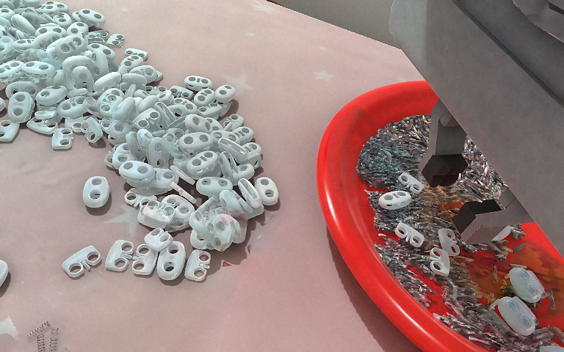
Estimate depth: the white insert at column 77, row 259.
213 millimeters
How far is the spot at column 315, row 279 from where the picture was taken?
233 millimeters
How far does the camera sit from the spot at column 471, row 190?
302 millimeters
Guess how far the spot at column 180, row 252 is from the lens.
220 millimeters
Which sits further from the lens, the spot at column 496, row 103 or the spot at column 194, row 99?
The spot at column 194, row 99
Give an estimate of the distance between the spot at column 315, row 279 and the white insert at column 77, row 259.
128 millimeters
